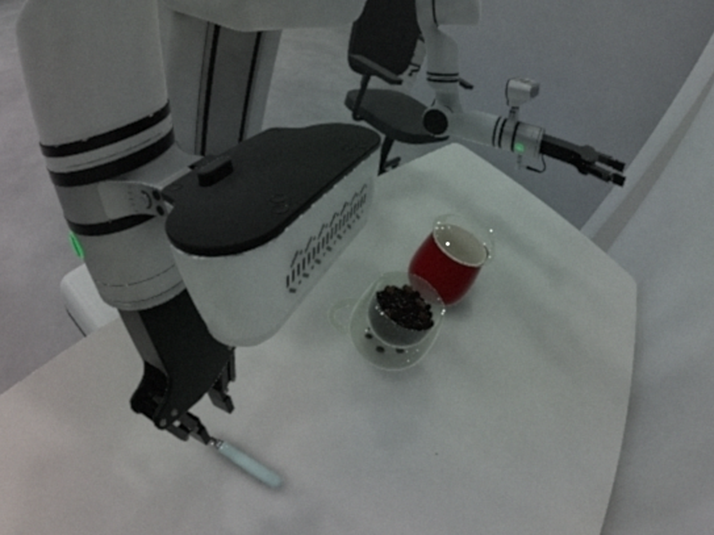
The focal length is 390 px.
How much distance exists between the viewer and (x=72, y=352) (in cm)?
31.7

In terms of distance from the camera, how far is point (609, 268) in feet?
2.63

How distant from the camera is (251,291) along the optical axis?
0.316ft

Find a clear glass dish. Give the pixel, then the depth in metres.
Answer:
(446, 230), 0.466 metres

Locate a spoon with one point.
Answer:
(242, 460)

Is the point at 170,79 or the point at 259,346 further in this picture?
the point at 170,79

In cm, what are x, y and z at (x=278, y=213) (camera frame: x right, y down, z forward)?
(-2.0, -1.4, 9.7)

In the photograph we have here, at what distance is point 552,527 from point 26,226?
6.171 ft

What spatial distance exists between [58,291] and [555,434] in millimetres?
1473

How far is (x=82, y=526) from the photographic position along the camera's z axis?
21.5cm

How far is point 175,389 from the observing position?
202 millimetres

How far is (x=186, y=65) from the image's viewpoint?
1.415 feet

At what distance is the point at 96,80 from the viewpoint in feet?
0.32

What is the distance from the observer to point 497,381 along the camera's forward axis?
18.26 inches

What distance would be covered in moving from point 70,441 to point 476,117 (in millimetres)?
718

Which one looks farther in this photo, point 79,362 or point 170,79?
point 170,79

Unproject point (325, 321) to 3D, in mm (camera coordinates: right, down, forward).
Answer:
(-37, 62, 449)

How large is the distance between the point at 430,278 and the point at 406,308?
89mm

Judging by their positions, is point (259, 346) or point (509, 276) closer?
point (259, 346)
